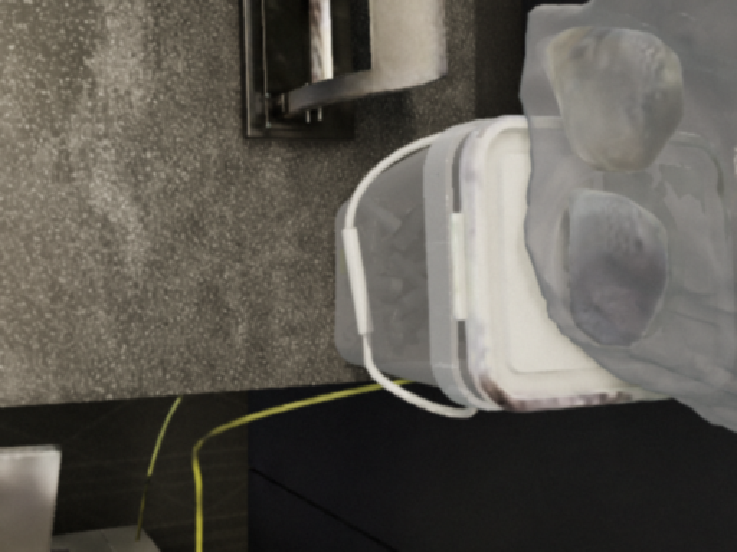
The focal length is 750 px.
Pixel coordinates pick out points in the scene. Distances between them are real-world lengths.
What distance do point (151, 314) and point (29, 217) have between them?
0.116m

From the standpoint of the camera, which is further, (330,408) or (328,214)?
(330,408)

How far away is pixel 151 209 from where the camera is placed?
604 mm

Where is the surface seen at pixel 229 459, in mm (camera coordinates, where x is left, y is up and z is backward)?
(281, -371, -1517)

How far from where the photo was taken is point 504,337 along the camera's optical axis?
18.15 inches

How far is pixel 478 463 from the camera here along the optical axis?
850 mm

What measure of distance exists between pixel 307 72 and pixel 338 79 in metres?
0.078

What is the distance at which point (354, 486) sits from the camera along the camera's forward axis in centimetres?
111.6

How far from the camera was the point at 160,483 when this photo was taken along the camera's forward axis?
4.753 feet

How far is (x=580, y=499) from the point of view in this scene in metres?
0.709

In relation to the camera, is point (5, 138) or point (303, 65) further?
point (303, 65)

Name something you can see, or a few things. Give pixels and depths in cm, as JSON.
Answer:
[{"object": "plastic bucket", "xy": [415, 296], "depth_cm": 52.7}]

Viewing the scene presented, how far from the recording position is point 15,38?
56.1 centimetres

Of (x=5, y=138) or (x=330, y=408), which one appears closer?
(x=5, y=138)

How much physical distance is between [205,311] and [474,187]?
0.275 metres

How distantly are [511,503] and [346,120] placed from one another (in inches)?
17.23

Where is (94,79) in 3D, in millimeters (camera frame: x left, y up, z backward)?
(214, 153, -586)

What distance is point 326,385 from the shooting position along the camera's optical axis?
1.209m
